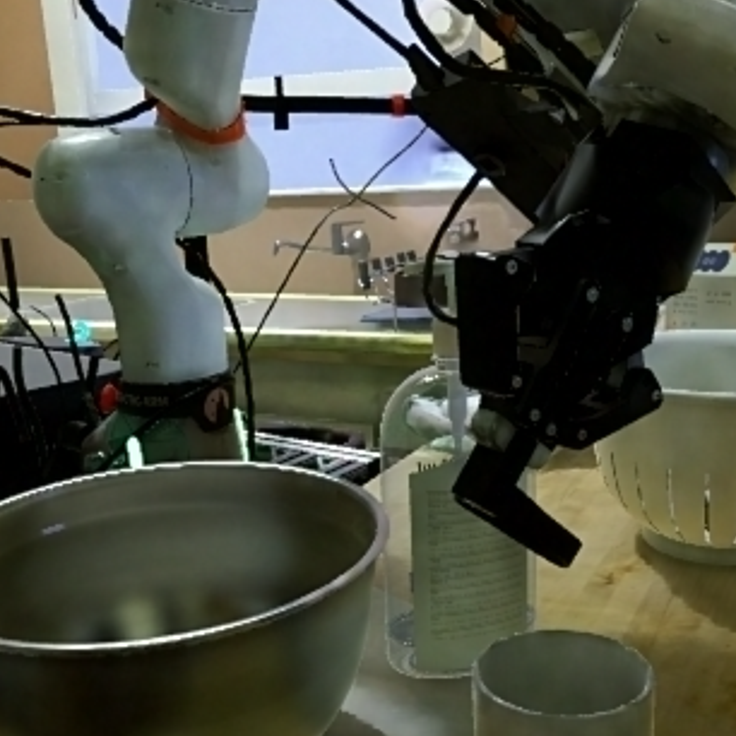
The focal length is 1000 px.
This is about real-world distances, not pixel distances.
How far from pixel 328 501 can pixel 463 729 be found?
0.16 metres

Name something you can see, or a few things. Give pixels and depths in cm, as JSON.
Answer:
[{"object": "steel bowl", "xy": [119, 645], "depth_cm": 42.5}]

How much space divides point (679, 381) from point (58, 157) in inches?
23.82

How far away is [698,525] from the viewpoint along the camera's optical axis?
764 millimetres

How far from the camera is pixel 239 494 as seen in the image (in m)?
0.67

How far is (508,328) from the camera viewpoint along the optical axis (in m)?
0.41

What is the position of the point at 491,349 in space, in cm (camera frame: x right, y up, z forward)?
(5.1, 0.7, 41.2)

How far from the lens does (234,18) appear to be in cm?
90.9

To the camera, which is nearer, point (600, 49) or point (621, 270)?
point (621, 270)

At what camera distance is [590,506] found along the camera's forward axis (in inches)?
37.18

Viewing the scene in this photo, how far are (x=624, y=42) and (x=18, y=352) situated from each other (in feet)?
2.75

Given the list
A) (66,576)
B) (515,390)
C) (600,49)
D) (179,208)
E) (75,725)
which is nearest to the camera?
(515,390)

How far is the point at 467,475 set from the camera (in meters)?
0.44

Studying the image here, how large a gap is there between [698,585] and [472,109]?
17.81 inches

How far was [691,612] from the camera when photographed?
0.72m

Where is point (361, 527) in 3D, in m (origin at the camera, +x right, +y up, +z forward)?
(-0.003, -0.096, 0.593)

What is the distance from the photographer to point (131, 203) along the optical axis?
948mm
